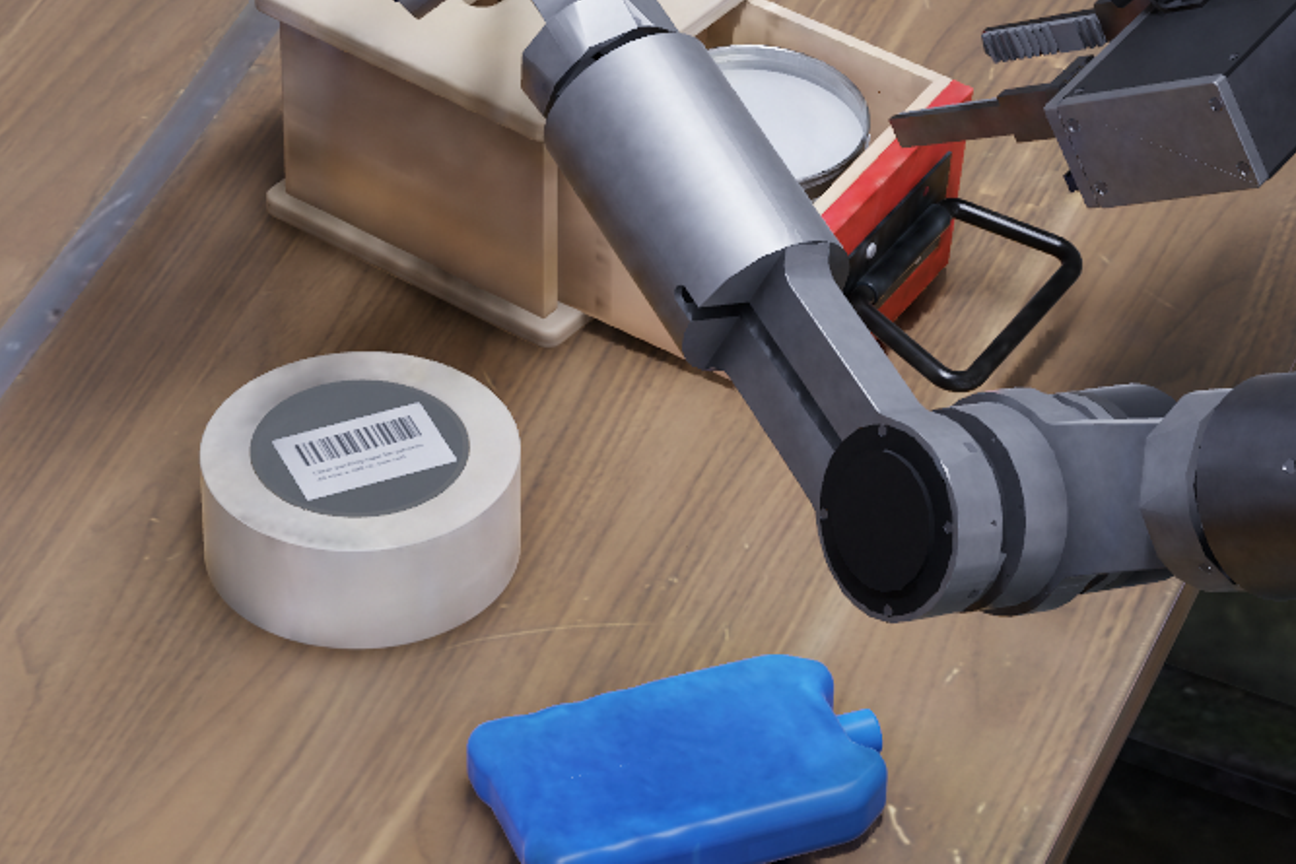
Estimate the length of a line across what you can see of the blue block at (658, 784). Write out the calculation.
True size ~ 14.3 cm
Opposite edges: (499, 823), (879, 730)
Size in the image = sqrt((879 - 499)**2 + (823 - 730)**2) = 391 px
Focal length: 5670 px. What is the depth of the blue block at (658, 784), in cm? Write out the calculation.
Depth = focal length * true size / size in the image = 5670 * 14.3 / 391 = 207.4 cm
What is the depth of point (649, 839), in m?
1.97
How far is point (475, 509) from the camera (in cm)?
207.3
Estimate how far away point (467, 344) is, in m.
2.23
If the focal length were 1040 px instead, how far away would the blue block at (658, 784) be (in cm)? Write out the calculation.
Depth = focal length * true size / size in the image = 1040 * 14.3 / 391 = 38.0 cm
